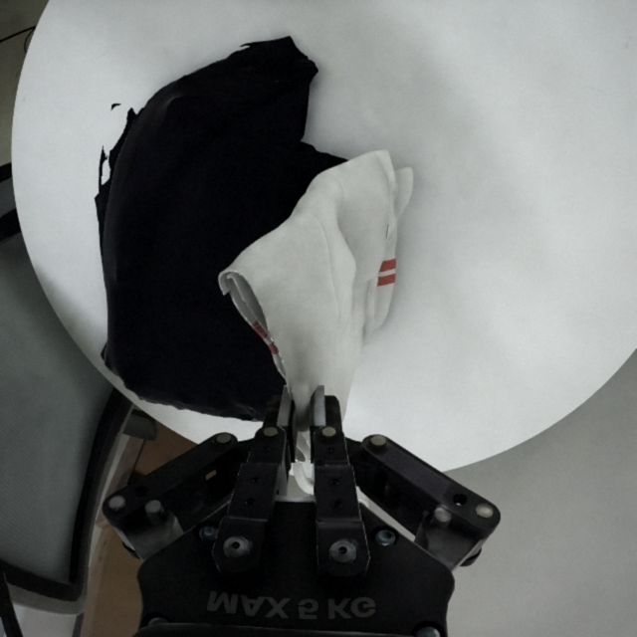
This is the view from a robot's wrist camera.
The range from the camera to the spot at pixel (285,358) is 14 centimetres.
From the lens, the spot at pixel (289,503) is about 9 centimetres away.
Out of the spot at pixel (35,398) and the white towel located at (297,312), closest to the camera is the white towel located at (297,312).
